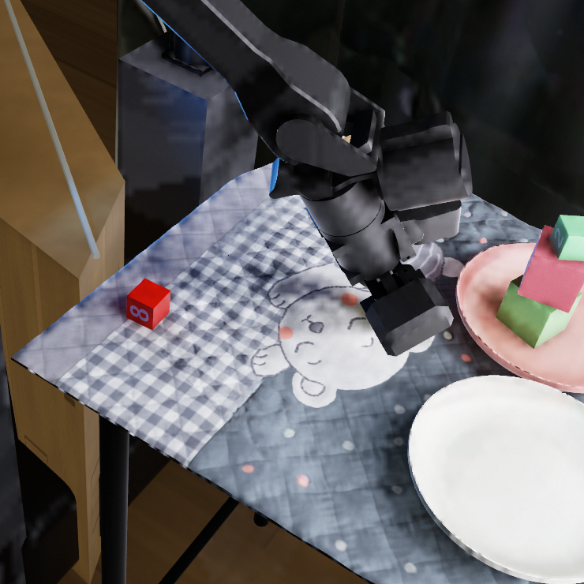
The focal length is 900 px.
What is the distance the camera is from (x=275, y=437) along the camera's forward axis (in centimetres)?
74.7

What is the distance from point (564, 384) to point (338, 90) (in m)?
0.340

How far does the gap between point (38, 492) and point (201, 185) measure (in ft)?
1.616

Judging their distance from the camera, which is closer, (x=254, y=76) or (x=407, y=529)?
(x=254, y=76)

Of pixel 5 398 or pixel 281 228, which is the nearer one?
pixel 281 228

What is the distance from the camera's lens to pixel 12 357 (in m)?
0.774

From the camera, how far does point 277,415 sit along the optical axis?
764 millimetres

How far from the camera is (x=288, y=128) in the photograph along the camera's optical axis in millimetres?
632

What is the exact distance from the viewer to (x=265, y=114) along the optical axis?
63.6cm

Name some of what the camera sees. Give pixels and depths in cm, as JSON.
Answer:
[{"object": "red cube", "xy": [552, 283], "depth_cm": 81.2}, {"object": "white plate", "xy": [541, 523], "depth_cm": 71.3}, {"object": "green cube", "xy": [525, 324], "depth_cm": 85.2}, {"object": "small green block", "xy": [565, 237], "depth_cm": 78.7}, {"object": "red number block", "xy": [148, 294], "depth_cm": 80.6}]

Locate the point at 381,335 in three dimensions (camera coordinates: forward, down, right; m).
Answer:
(0.721, 0.035, 0.072)

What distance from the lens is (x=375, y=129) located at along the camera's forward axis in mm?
672

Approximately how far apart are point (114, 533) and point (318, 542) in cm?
33.3

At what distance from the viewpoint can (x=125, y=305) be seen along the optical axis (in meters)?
0.833

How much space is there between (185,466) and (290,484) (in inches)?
3.34

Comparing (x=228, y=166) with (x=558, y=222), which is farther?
(x=228, y=166)

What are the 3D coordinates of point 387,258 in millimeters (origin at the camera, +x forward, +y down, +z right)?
(745, -28, 79)

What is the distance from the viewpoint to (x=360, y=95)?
68.8 centimetres
